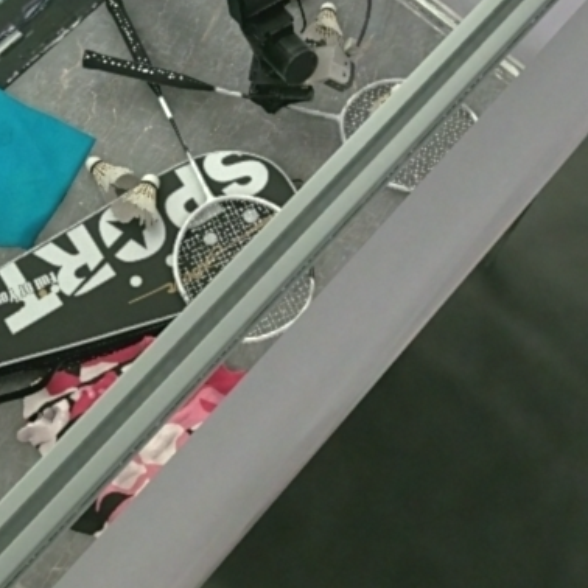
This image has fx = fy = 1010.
The white shuttlecock near 94,165 sits 1.59 meters from the camera.
In this photo, of pixel 260,22 and pixel 35,143, the more distant one is pixel 35,143.
Looking through the camera, pixel 133,106 is about 1.65 meters away.
The black badminton racket bag near 87,290 appears at a camera distance of 1.50 meters.
Pixel 322,554 is more remote from the camera than pixel 151,283 by 0.67 meters.
Measured from the camera, pixel 417,554 is 2.19 meters away.
In this image, the depth of pixel 490,472 is roughly 2.26 meters.
